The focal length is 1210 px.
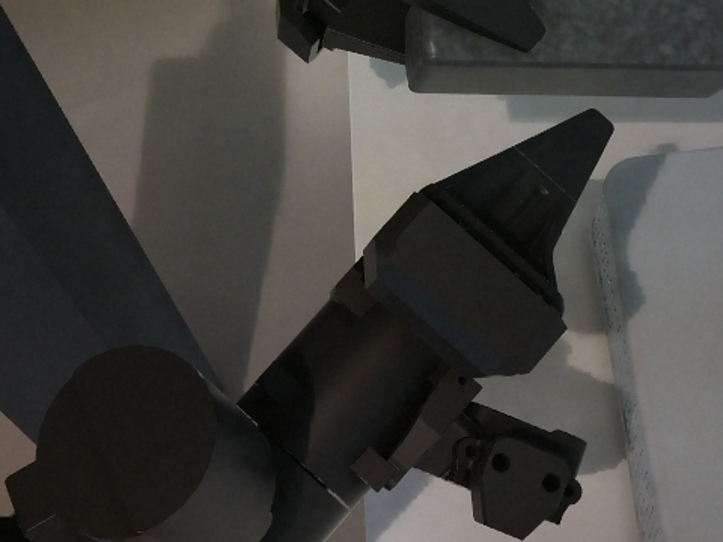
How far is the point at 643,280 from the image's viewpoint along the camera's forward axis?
0.543m

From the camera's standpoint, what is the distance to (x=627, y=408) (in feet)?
1.829

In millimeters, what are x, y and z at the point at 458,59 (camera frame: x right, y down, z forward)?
(35, -76, 438)

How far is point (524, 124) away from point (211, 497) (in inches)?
14.82

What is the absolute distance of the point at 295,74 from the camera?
1.656 m

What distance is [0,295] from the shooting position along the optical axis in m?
0.917

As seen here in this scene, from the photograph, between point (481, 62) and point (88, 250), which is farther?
point (88, 250)

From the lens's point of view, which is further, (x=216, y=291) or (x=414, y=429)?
(x=216, y=291)

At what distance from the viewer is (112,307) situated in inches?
40.55

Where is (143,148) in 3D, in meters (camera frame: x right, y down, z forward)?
(-0.295, -0.166, 1.630)

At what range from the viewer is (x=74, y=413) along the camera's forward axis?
0.353 metres

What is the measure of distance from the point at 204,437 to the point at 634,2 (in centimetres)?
23.0

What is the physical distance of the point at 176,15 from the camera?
5.685ft

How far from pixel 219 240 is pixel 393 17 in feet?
3.526

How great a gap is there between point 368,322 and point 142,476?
4.41 inches

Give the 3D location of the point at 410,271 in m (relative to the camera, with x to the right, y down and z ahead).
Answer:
(0.014, 0.000, 0.355)

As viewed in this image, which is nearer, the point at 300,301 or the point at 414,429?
the point at 414,429

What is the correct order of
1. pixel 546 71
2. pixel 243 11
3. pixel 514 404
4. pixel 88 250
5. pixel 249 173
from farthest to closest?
pixel 243 11 > pixel 249 173 > pixel 88 250 > pixel 514 404 > pixel 546 71

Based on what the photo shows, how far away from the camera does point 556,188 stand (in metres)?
0.400

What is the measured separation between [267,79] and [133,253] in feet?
1.994

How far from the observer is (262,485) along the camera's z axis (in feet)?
1.227

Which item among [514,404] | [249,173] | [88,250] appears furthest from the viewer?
[249,173]

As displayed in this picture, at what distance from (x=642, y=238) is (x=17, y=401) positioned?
71.8 centimetres
